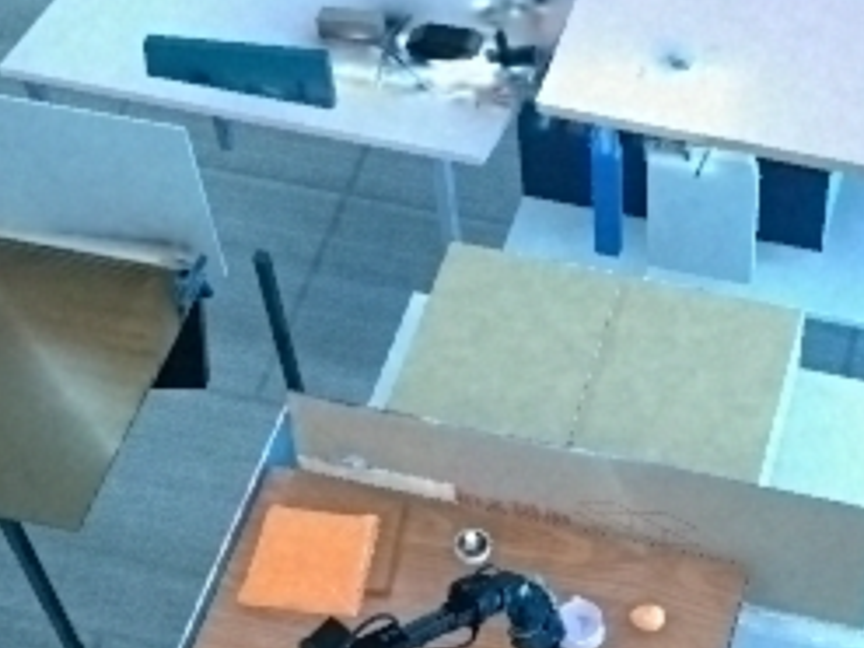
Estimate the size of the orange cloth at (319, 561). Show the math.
Physical size ≈ 14.1 cm
Endpoints: (256, 555), (366, 567)
Size in the image = sqrt((366 - 256)^2 + (567 - 555)^2) = 111 px
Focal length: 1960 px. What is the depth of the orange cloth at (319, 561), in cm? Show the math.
Distance = focal length * physical size / size in the image = 1960 * 14.1 / 111 = 249.0 cm
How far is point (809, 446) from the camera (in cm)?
269.0
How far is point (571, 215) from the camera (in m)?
3.211
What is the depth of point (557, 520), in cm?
249.0
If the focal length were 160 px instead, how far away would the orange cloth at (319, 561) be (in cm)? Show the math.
Distance = focal length * physical size / size in the image = 160 * 14.1 / 111 = 20.3 cm
